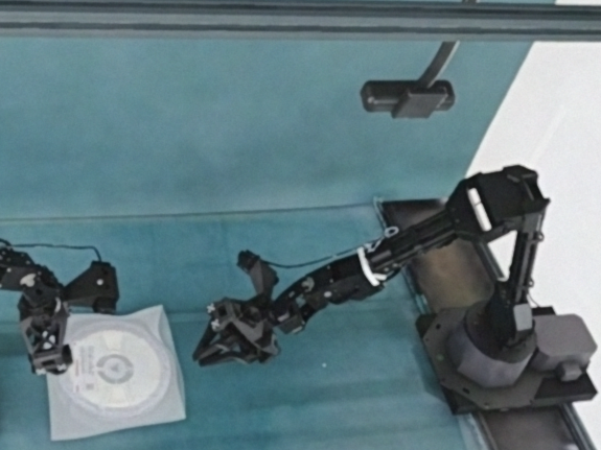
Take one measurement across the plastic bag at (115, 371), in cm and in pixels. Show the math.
Actual size ~ 21.5 cm
Edge pixels: (47, 379), (179, 365)
Apparent size = sqrt((179 - 47)**2 + (379 - 365)**2) = 133 px
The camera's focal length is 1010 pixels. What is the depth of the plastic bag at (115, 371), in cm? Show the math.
Distance = focal length * actual size / apparent size = 1010 * 21.5 / 133 = 163.3 cm
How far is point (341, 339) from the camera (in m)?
1.76
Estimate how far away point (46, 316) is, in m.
1.43
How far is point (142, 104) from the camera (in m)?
1.70
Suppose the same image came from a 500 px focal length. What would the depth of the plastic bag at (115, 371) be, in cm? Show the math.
Distance = focal length * actual size / apparent size = 500 * 21.5 / 133 = 80.8 cm
